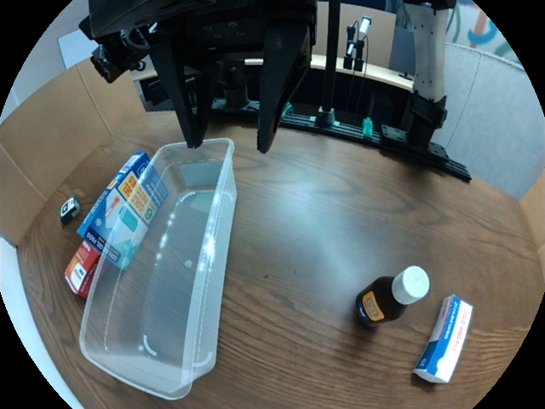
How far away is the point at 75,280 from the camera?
0.623 feet

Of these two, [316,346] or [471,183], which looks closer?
[316,346]

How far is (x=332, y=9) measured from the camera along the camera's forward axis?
245 mm

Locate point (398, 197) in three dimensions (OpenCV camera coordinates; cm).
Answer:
(24.3, -1.4, 32.8)

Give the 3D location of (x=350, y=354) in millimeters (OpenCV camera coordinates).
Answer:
(93, 179, 174)

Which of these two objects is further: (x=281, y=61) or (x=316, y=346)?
(x=316, y=346)

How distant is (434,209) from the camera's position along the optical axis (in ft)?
1.000

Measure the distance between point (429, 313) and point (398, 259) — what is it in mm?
100

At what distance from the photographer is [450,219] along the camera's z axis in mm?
286

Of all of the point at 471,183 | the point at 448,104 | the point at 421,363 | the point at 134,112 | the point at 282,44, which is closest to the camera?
the point at 282,44

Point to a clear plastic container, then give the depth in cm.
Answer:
(147, 347), 17.5 cm

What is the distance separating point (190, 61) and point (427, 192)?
1.507 feet

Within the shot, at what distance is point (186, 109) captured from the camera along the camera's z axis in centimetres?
10.9

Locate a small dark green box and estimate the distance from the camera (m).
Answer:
[65, 210], 0.302 m

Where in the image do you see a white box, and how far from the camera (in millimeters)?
[443,347], 132 millimeters

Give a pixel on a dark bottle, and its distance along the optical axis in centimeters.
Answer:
(383, 302), 15.0 centimeters

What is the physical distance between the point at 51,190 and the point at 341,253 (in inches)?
36.12

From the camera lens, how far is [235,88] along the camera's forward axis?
0.454 m

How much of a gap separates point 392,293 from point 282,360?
0.143 meters

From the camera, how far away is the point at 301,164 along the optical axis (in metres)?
0.390

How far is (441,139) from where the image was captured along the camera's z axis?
101.8 cm
